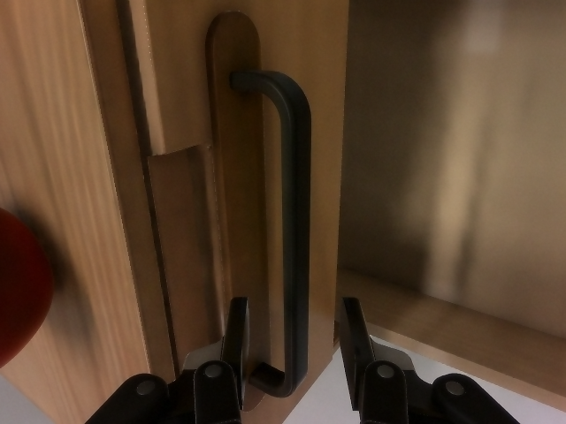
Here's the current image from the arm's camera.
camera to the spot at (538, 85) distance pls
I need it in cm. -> It's 28.5 cm away.
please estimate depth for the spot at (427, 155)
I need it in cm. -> That's 34.5 cm.
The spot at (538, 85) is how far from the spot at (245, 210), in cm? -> It comes to 23.4 cm.
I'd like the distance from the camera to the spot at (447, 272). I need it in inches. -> Close to 14.6 in.
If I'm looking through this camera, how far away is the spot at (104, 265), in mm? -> 171 mm, roughly.
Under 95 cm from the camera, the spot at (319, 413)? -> Yep.
